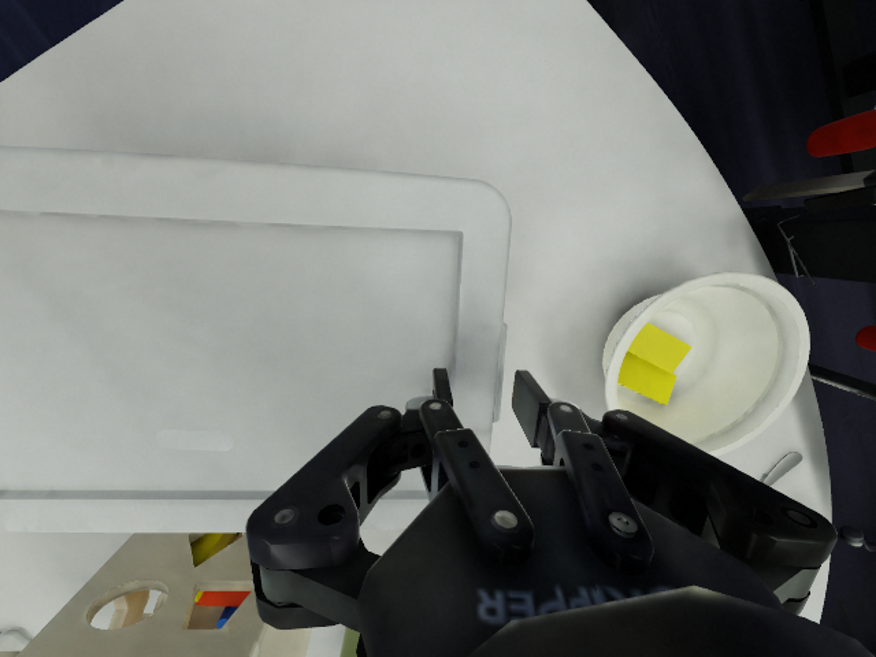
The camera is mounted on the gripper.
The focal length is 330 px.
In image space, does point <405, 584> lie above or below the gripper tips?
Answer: Below.
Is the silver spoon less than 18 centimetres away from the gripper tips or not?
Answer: No.
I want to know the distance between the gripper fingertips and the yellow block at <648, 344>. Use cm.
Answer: About 20.3 centimetres.
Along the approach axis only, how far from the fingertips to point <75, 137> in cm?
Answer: About 12.5 centimetres.
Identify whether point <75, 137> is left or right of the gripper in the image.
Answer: Left.
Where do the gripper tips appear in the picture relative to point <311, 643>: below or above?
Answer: Above.
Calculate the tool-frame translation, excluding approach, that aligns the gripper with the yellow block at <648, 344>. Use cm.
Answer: 16.8 centimetres to the right and 1.8 centimetres down.
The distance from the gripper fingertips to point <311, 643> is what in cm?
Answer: About 45.0 centimetres.
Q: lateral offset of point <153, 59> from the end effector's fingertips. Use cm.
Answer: 21.3 centimetres to the left.
